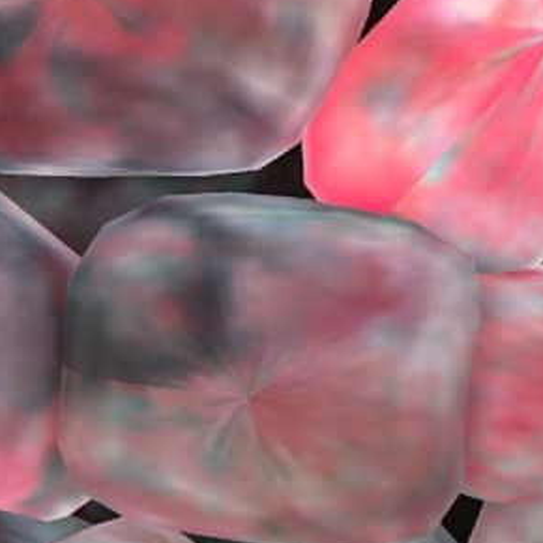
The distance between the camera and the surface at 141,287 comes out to 114 mm.
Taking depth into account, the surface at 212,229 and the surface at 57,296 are 20 mm apart.
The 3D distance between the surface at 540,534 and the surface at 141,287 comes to 49 mm.
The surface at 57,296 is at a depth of 125 mm.
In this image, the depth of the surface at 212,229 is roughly 118 mm.
